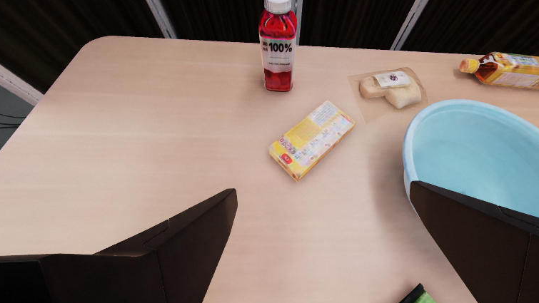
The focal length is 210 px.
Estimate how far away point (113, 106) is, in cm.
40.3
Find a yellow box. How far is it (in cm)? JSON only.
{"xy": [323, 120], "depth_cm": 38.9}
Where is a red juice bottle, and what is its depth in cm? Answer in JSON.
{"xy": [279, 38], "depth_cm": 33.7}
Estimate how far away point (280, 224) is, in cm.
31.8
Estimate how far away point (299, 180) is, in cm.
35.2
